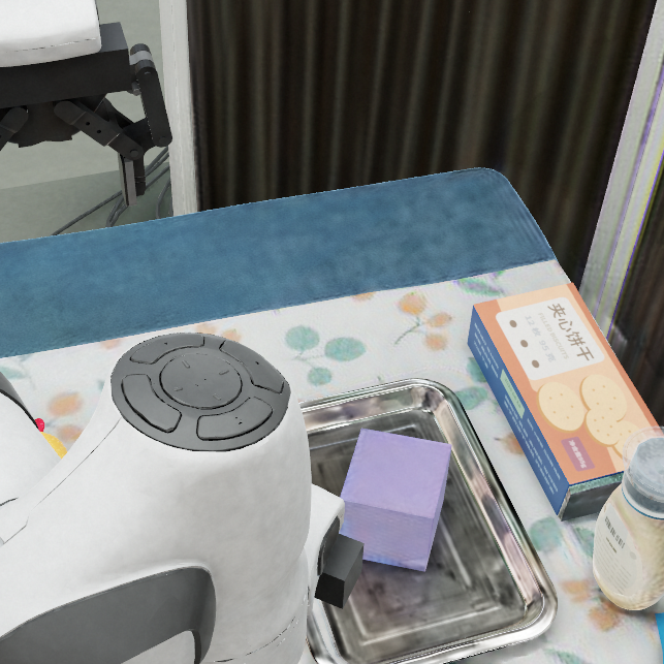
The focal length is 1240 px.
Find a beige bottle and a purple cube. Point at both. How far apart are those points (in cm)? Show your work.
Beige bottle: at (653, 562), depth ≈ 86.0 cm
Purple cube: at (403, 500), depth ≈ 89.5 cm
Difference in the image plane ≈ 17.4 cm
Depth difference = 89.5 − 86.0 = 3.5 cm
Distance = √(difference in the image plane² + depth difference²) = √(17.4² + 3.5²) = 17.7 cm
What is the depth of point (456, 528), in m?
0.96
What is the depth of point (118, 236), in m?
1.21
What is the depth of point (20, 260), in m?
1.18
